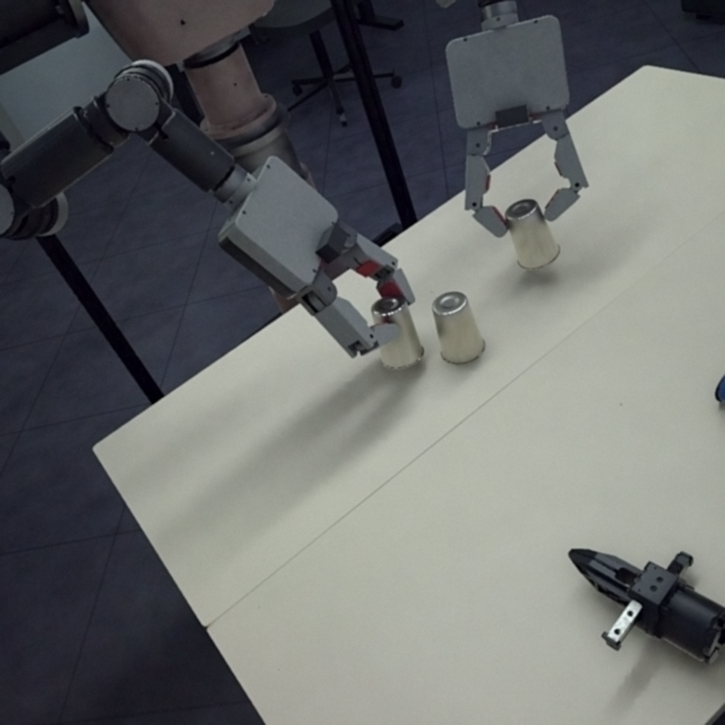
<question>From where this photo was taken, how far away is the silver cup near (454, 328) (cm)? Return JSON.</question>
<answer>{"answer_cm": 97.4}</answer>
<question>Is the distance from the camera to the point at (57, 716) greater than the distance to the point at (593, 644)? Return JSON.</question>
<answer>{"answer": true}</answer>
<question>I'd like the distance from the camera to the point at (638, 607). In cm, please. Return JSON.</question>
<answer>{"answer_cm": 65.3}</answer>
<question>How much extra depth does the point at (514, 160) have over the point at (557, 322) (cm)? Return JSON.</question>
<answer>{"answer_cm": 33.0}</answer>
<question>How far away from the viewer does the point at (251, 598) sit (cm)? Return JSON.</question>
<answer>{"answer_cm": 84.2}</answer>
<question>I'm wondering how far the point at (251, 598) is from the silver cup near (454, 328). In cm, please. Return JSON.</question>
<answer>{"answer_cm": 40.8}</answer>
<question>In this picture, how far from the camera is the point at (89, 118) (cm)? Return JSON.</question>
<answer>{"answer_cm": 85.9}</answer>
